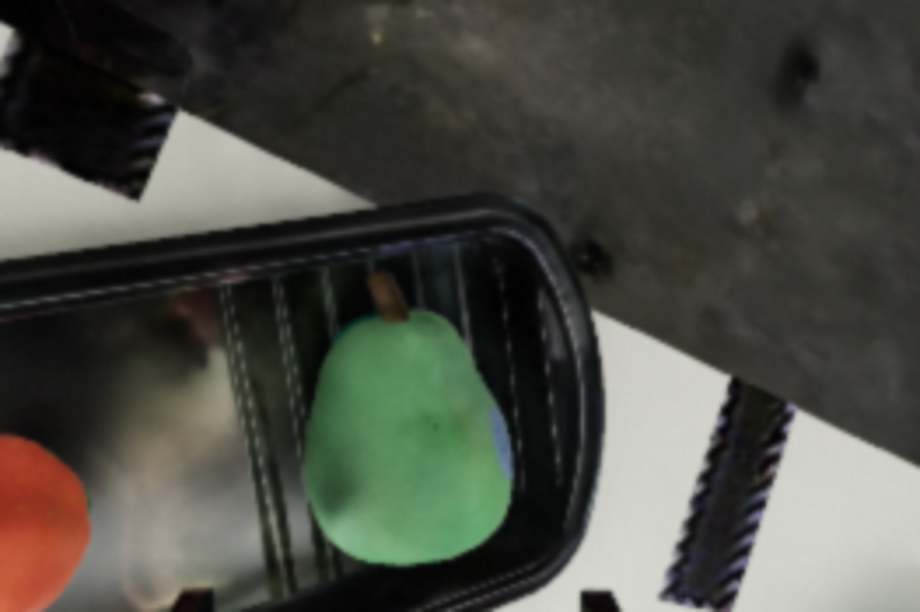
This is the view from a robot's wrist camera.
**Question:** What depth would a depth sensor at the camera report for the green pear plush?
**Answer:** About 0.193m

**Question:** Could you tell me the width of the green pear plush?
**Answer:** About 0.062m

